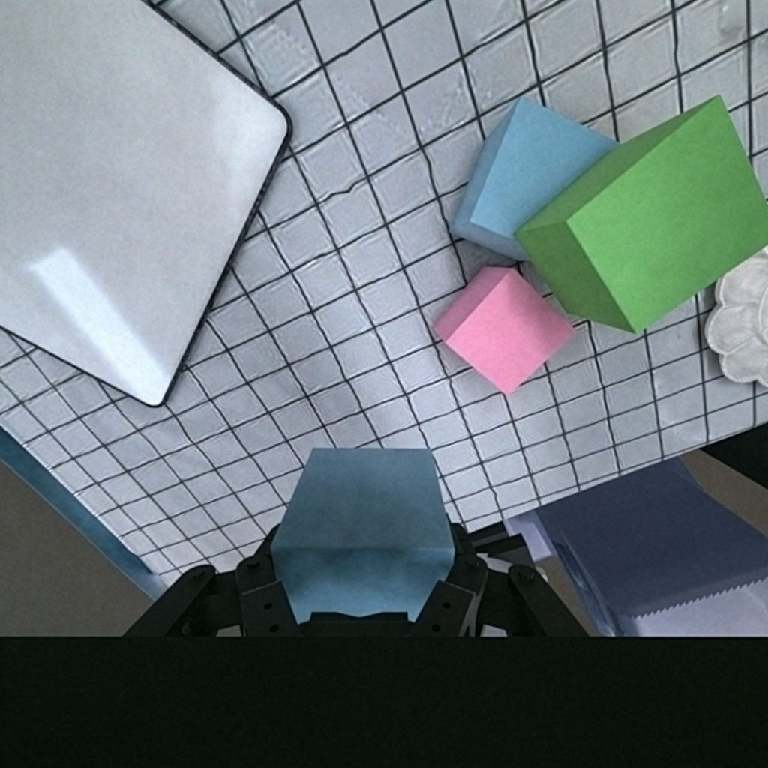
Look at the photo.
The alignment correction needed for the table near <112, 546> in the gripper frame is 35 centimetres left and 16 centimetres down.
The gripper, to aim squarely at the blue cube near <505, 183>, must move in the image up.
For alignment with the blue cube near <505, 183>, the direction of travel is right.
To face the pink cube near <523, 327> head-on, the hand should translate 11 centimetres right and 11 centimetres up.
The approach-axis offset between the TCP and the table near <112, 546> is 23 centimetres.
